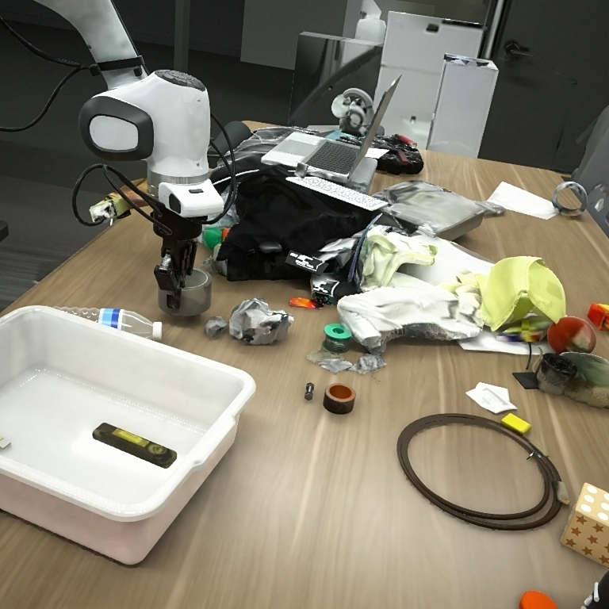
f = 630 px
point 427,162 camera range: 2.25 m.
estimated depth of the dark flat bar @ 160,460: 0.75 m.
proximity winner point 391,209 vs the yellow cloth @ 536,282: The yellow cloth @ 536,282.
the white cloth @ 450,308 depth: 1.13 m.
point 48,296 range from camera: 1.08 m.
